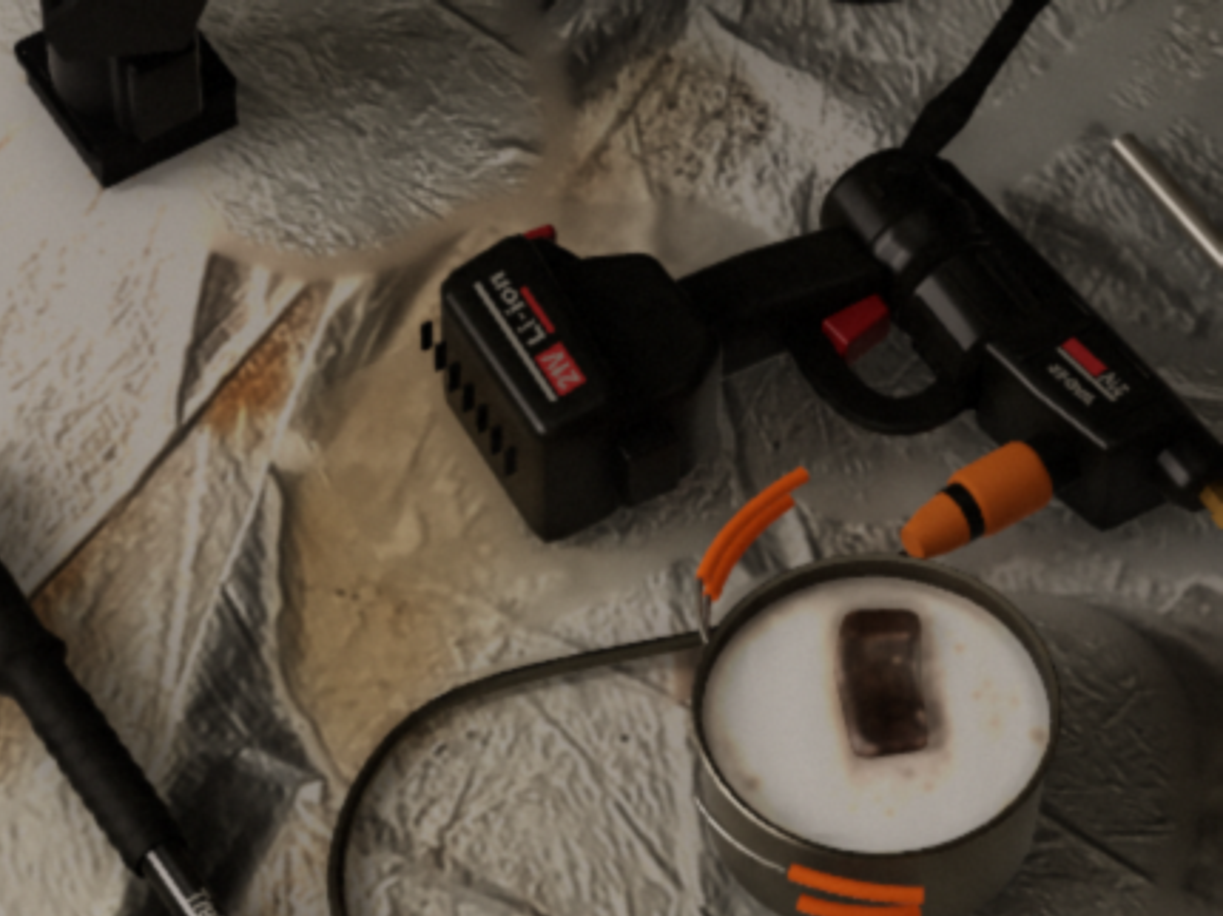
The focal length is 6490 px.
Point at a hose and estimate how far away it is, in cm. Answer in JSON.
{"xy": [388, 749], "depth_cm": 230.9}
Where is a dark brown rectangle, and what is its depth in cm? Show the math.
Location: (900, 718)
Edges: (836, 686), (921, 679)
Apparent span = √((921 − 836)² + (686 − 679)²) = 85 px
Actual span ≈ 2.9 cm
Distance = focal length × actual span / apparent span = 6490 × 2.9 / 85 = 221.4 cm
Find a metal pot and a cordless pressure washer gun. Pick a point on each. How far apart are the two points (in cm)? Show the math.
Metal pot: at (891, 869), depth ≈ 221.0 cm
Cordless pressure washer gun: at (561, 439), depth ≈ 230.1 cm
Difference in the image plane ≈ 18.5 cm
Depth difference = 230.1 − 221.0 = 9.1 cm
Distance = √(difference in the image plane² + depth difference²) = √(18.5² + 9.1²) = 20.6 cm
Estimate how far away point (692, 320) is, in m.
2.335
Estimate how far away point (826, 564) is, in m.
2.266
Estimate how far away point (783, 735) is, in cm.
223.8
